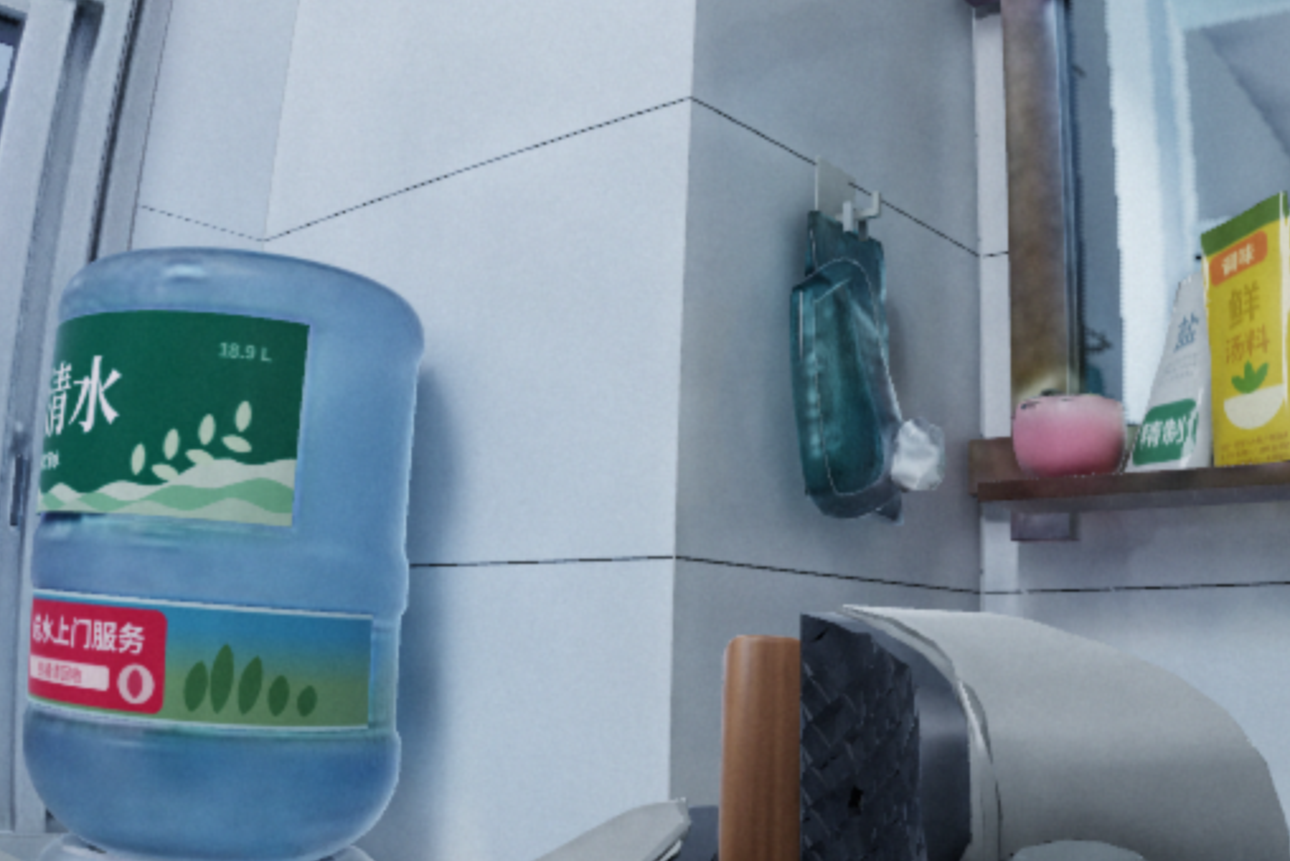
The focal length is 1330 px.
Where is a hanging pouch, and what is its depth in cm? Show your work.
Position in the image: (849, 316)
Endpoints: (833, 218), (884, 523)
Size in pixels = sqrt((884 - 833)^2 + (523 - 218)^2) = 309 px
True size: about 22.5 cm
Distance = focal length * true size / size in pixels = 1330 * 22.5 / 309 = 96.8 cm
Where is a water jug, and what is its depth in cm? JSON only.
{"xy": [270, 681], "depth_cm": 76.4}
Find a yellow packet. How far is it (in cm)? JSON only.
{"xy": [1248, 387], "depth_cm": 93.6}
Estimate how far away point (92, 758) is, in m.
0.728
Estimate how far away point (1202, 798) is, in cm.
6.5
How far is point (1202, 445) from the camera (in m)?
0.969
